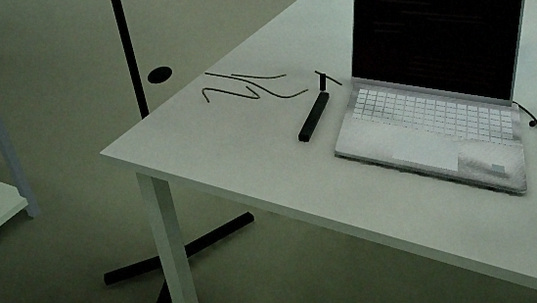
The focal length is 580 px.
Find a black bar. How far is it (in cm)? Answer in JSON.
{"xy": [313, 115], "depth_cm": 131.5}
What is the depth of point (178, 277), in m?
1.532
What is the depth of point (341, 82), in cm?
146.6
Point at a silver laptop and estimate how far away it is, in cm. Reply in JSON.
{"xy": [459, 114], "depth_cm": 126.4}
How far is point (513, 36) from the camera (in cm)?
122.4
